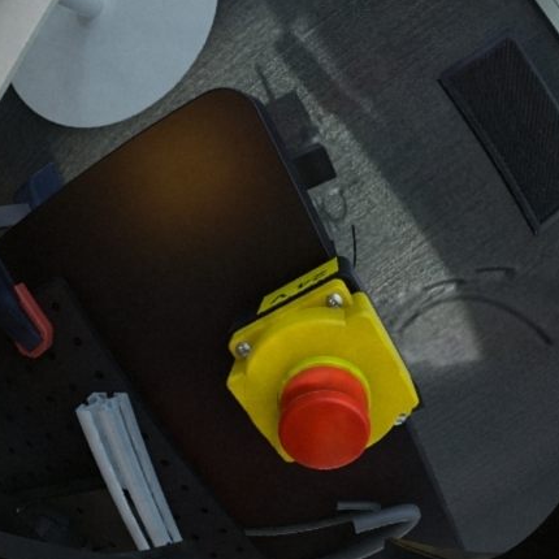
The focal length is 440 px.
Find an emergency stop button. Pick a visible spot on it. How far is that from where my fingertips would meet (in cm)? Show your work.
Where the fingertips would meet: at (289, 551), depth ≈ 13.3 cm
Emergency stop button: at (300, 341), depth ≈ 18.1 cm
Forward = object depth - fingertip depth = 18.1 - 13.3 = 4.8 cm
Right of the fingertips ≈ 0.4 cm
Down from the fingertips ≈ -6.9 cm
Straight-line distance = sqrt(forward^2 + right^2 + down^2) = sqrt(4.8^2 + 0.4^2 + (-6.9)^2) = 8.4 cm
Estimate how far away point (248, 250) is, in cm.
23.2
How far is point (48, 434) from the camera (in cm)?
26.9
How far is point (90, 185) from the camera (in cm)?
22.3
